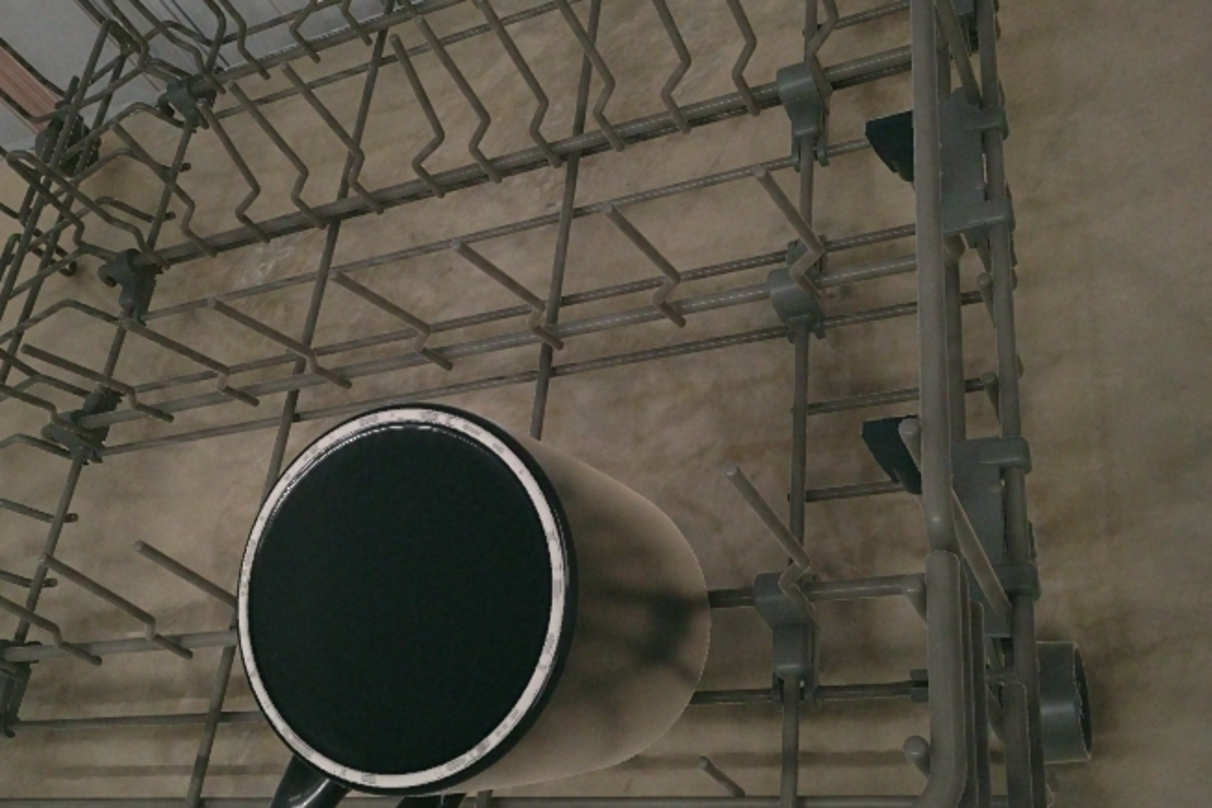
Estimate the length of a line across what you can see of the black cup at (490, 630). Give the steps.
Physical span ≈ 11.6 cm
Edges: (243, 668), (707, 598)
Span in pixels = √((707 − 243)² + (668 − 598)²) = 469 px
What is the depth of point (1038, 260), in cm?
40.6
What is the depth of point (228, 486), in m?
0.538
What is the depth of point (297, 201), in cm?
50.9
